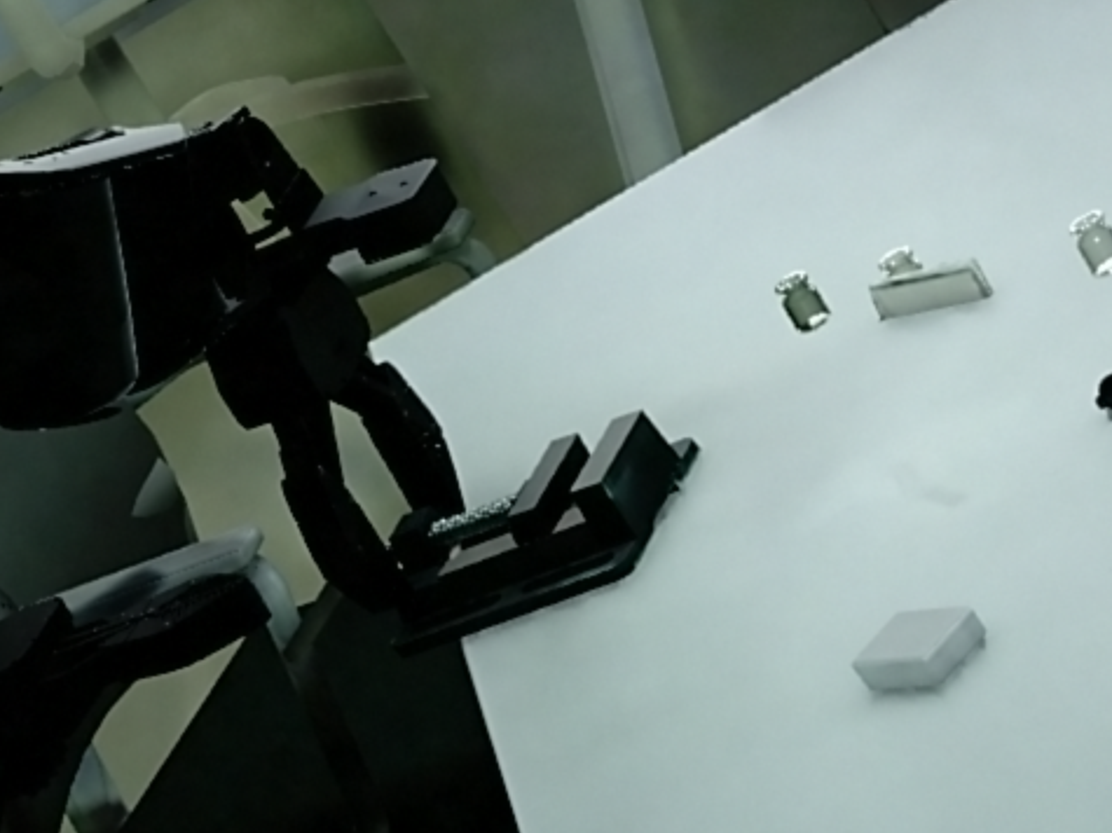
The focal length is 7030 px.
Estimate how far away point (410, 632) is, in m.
3.774
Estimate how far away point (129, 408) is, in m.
4.779
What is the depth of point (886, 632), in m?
3.392
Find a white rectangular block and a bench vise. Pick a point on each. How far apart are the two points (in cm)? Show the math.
White rectangular block: at (909, 635), depth: about 337.4 cm
Bench vise: at (591, 508), depth: about 371.3 cm
Offset across the image: about 15.1 cm
Depth offset = 371.3 - 337.4 = 33.9 cm
Straight-line distance = sqrt(offset across the image^2 + depth offset^2) = sqrt(15.1^2 + 33.9^2) = 37.1 cm
